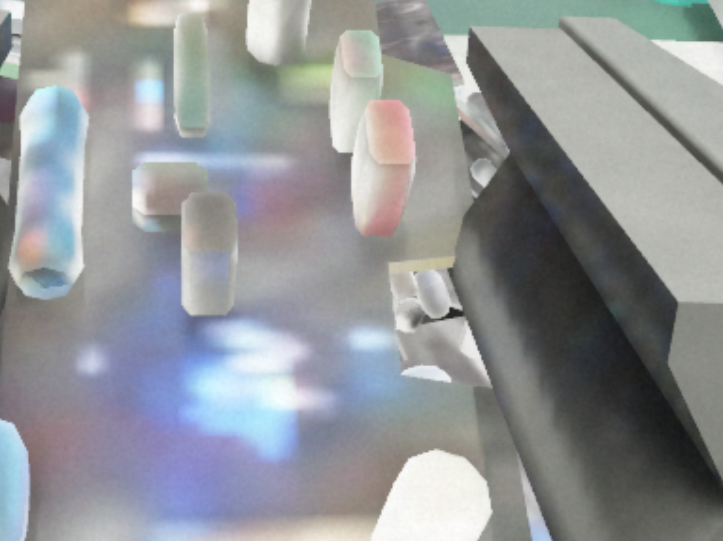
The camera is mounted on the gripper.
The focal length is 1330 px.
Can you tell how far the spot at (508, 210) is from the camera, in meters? Looks like 0.107 m.
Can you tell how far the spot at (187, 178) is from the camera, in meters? Looks like 0.111 m.
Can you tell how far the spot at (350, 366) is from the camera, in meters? Looks like 0.104 m.
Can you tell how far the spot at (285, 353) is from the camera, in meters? Looks like 0.104 m.
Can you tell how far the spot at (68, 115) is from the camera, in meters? Looks like 0.109 m.
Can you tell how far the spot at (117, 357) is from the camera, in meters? Looks like 0.102 m.
